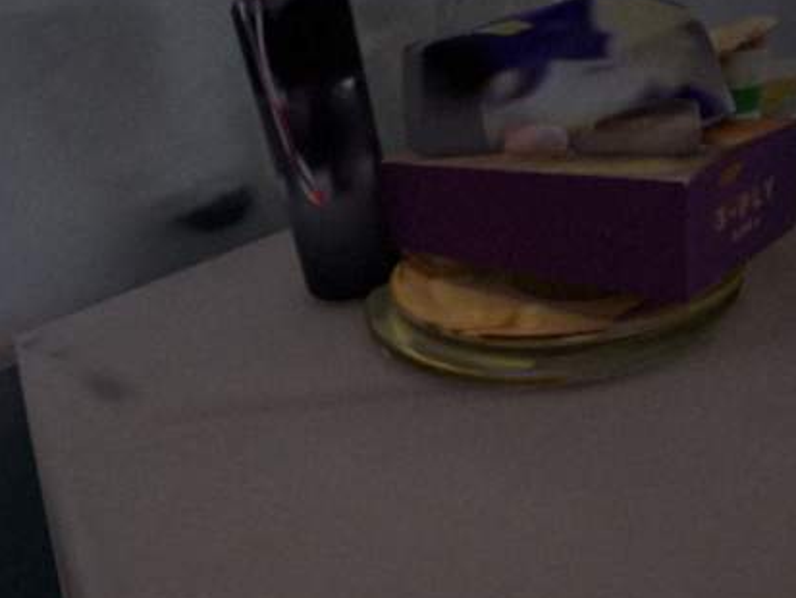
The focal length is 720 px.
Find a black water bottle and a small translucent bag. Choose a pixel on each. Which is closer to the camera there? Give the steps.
Black water bottle: pixel (340, 130), depth ≈ 49.9 cm
Small translucent bag: pixel (681, 135), depth ≈ 38.7 cm
Depths: 38.7 < 49.9
Answer: small translucent bag
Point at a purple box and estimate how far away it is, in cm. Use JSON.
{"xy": [494, 224], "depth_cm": 44.9}
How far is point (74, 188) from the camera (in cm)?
67.4
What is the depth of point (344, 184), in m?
0.512
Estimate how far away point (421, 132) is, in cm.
49.1
